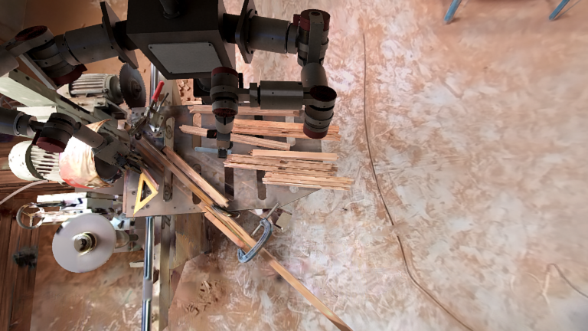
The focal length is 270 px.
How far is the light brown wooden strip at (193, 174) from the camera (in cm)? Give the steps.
True size ≈ 40.8 cm
Edges: (163, 147), (228, 206)
Size in the image = √((228 - 163)² + (206 - 147)²) = 88 px
Depth = focal length · true size / size in the image = 270 · 40.8 / 88 = 125.2 cm
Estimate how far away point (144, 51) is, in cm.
90.1
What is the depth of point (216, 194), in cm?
121.1
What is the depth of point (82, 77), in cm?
135.1
